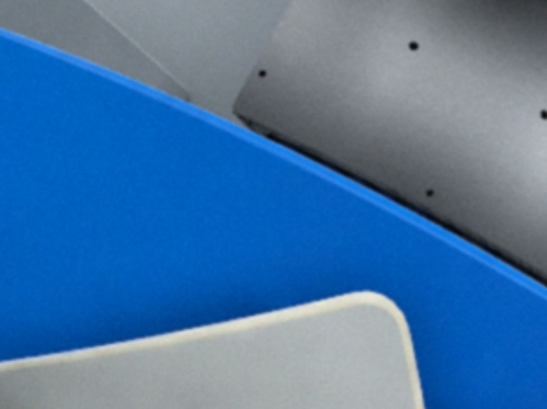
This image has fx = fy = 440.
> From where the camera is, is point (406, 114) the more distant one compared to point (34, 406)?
Yes
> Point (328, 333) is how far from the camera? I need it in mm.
Approx. 63mm
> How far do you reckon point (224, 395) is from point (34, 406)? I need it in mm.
Approx. 42mm
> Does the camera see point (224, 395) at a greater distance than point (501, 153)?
No
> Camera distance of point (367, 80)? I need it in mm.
Approx. 512mm
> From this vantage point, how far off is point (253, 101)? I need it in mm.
Approx. 536mm
